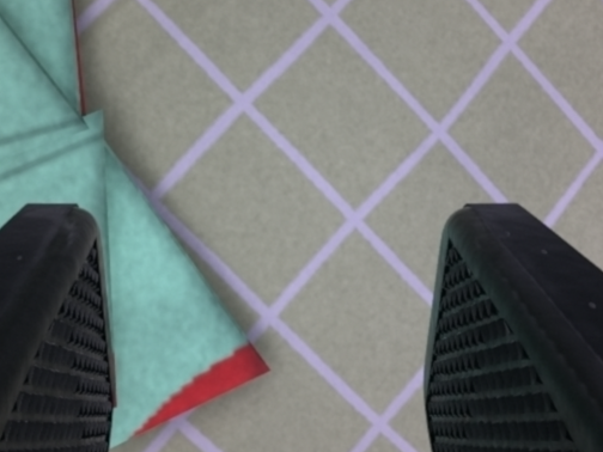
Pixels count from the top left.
1. Is pixel [138, 362] less than 40 cm out from the lens? (yes/no)
yes
2. Checking: how far is pixel [317, 168] from my camera right now?
Close to 26.4 cm.
3. Not the pixel distance, the real one: how far is pixel [317, 168] from pixel [302, 178]?
Estimated: 0.6 cm.
4. Of pixel [297, 6] and pixel [485, 325], which has the smaller depth?
Pixel [485, 325] is closest.
5. Note to self: check how much farther pixel [302, 178] is from the camera than pixel [52, 46].
Pixel [302, 178] is farther by 3.5 cm.
6. Can you tell how far pixel [55, 187] is from the camera?
Maybe 22.4 cm.
